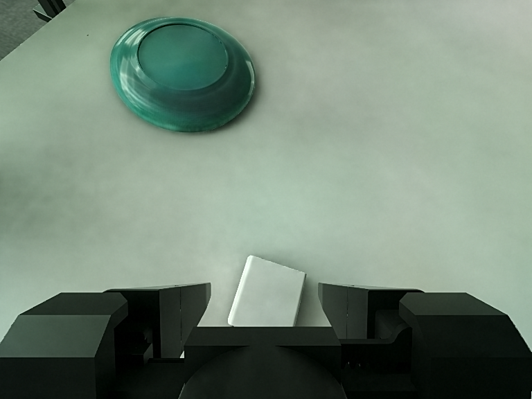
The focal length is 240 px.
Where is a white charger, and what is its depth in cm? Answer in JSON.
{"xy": [267, 280], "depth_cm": 22.5}
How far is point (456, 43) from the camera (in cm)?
43.1
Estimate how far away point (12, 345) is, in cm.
8.1
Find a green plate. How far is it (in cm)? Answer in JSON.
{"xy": [161, 60], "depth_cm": 28.1}
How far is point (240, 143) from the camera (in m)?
0.295
